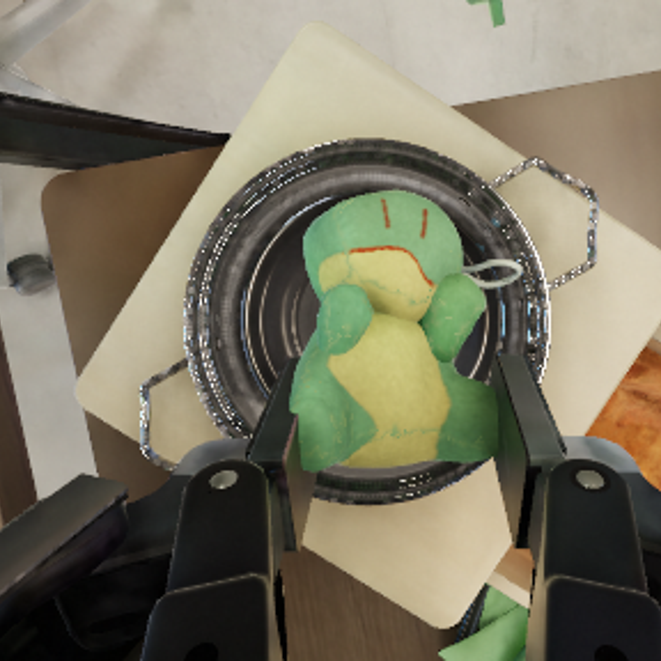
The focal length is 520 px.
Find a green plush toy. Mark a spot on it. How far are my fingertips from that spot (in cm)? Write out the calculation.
Where the fingertips would meet: at (406, 389), depth ≈ 12.4 cm
Green plush toy: at (363, 343), depth ≈ 10.9 cm
Forward = object depth - fingertip depth = 10.9 - 12.4 = -1.5 cm
Right of the fingertips ≈ -0.9 cm
Down from the fingertips ≈ -1.1 cm
Distance = sqrt(forward^2 + right^2 + down^2) = sqrt((-1.5)^2 + (-0.9)^2 + (-1.1)^2) = 2.1 cm
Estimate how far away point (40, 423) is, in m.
0.975
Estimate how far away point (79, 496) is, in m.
0.073
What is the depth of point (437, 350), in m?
0.117
